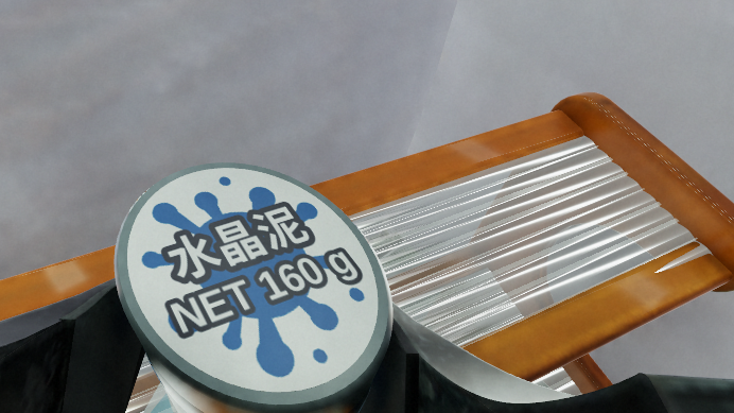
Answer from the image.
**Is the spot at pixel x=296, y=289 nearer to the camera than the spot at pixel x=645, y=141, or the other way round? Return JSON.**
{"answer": "spot at pixel x=296, y=289"}

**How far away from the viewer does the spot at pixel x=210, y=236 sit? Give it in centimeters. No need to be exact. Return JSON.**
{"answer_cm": 10}

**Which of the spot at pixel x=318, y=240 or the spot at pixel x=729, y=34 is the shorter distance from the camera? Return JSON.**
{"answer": "spot at pixel x=318, y=240"}

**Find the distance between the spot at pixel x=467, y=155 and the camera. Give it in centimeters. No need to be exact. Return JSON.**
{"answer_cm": 22}

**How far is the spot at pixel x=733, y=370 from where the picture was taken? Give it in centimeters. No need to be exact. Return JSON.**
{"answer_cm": 36}

